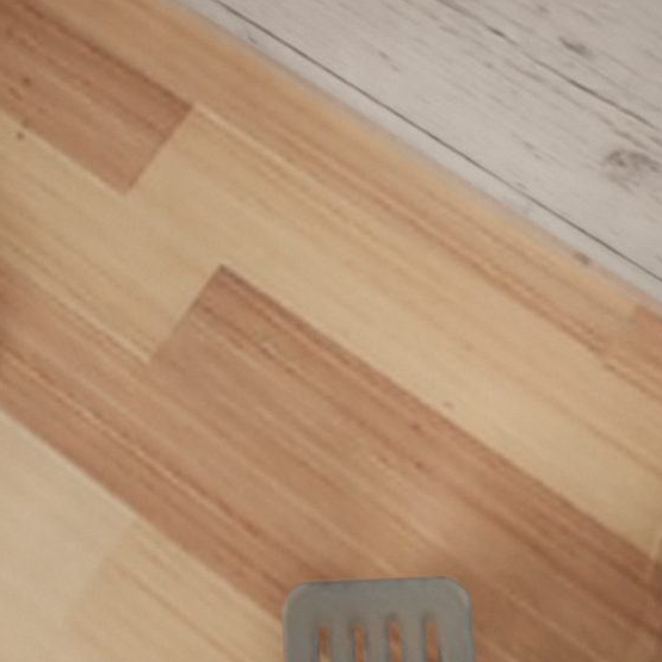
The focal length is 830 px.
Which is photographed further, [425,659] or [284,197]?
[284,197]

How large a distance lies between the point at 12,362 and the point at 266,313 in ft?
0.209

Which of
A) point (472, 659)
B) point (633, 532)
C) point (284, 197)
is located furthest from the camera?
point (284, 197)

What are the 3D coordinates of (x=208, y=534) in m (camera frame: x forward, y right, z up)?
(0.192, -0.029, -0.047)

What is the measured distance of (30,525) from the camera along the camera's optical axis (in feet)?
0.643

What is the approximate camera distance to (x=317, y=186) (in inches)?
8.14

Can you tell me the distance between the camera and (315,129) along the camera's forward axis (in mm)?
210

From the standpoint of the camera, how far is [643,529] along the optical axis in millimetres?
186

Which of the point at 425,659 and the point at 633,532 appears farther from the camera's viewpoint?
the point at 633,532

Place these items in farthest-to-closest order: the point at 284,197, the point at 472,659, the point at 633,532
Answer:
the point at 284,197 → the point at 633,532 → the point at 472,659

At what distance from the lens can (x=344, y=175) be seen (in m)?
0.207

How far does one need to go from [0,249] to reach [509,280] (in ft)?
0.416

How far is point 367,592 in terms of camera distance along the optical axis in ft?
0.464

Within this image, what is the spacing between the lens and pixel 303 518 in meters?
0.192

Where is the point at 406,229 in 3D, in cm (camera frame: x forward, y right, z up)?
(20.3, 1.8, 2.5)

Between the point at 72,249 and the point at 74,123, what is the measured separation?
34mm

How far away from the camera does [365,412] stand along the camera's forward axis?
19.5 cm

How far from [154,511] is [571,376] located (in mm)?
103

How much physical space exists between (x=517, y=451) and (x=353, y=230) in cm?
6.6

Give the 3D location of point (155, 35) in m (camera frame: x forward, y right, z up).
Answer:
(0.218, -0.046, 0.077)

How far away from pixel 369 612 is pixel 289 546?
5.3 centimetres

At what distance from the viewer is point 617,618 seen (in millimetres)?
182
